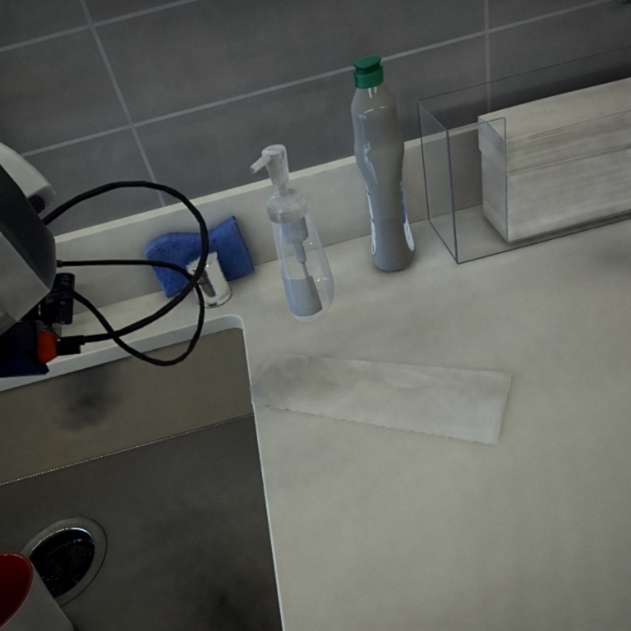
| the flat whitish rectangle at (312, 390) camera distance | 22.8 in |
| the clear soap pump bottle at (302, 252) camera distance | 24.6 in |
| farther object (the clear napkin holder at (470, 225) | the point at (496, 423)) | The clear napkin holder at (470, 225) |
| point-to-point distance the point at (496, 423)–the point at (347, 90) | 15.9 in |
| direct distance the clear napkin holder at (470, 225)–the dish soap bottle at (383, 125) | 5.9 in |
| the clear soap pump bottle at (302, 252) to the flat whitish rectangle at (312, 390) dist | 5.7 in |
| the point at (174, 394)/the dish soap bottle at (383, 125) closer to camera | The dish soap bottle at (383, 125) |
